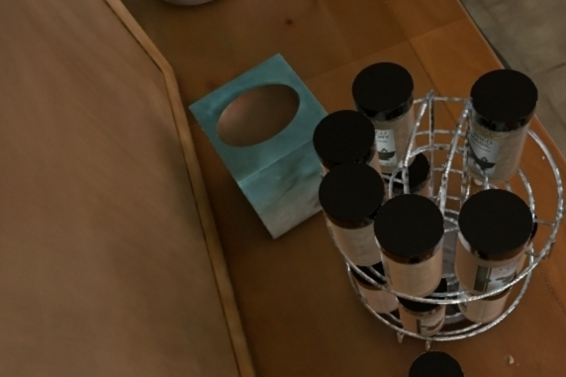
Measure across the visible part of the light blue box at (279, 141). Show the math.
True size ≈ 10.8 cm
Edge pixels: (230, 173), (326, 112)
Size in the image = √((326 − 230)² + (173 − 112)²) = 114 px
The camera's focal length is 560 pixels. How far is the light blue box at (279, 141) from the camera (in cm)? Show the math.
Distance = focal length × true size / size in the image = 560 × 10.8 / 114 = 53.1 cm
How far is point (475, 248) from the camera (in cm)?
34.1
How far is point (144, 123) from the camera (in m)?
0.56
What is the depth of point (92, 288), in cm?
34.1
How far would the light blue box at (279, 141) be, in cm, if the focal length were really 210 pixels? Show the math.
Distance = focal length × true size / size in the image = 210 × 10.8 / 114 = 19.9 cm
